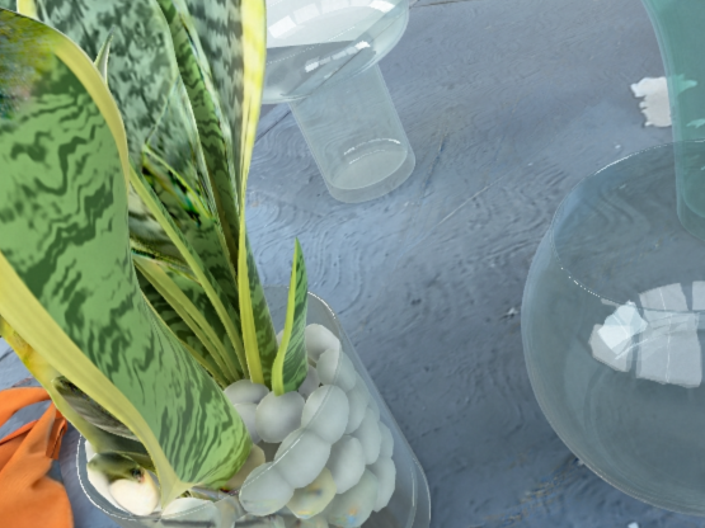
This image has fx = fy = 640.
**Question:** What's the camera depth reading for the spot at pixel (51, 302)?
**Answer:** Approx. 16.6 cm

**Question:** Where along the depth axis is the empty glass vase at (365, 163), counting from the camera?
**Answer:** Approx. 61.7 cm

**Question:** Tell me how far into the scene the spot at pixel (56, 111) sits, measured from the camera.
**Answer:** Approx. 17.3 cm

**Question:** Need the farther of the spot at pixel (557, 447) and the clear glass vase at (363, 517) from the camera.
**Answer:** The spot at pixel (557, 447)

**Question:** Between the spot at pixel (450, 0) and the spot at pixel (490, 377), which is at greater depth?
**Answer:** The spot at pixel (450, 0)

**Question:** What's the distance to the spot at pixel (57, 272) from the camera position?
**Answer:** Approx. 17.1 cm

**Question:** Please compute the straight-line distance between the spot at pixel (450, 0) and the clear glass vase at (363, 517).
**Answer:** Approx. 90.2 cm

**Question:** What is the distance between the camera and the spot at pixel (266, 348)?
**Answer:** Approx. 31.5 cm

